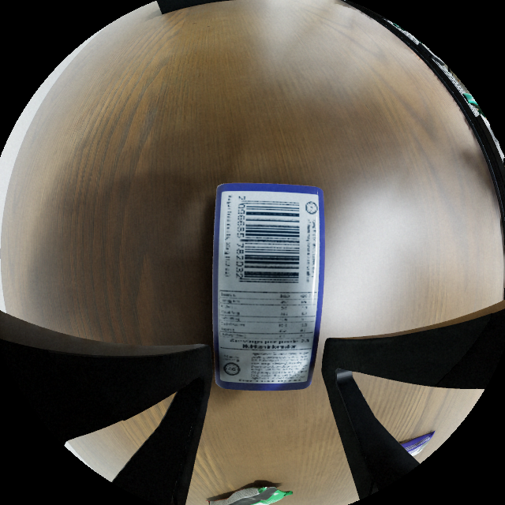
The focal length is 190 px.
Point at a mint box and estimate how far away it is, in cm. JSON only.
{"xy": [273, 218], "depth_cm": 5.9}
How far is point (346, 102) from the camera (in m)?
0.083
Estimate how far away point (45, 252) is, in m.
0.084
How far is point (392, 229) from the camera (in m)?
0.080
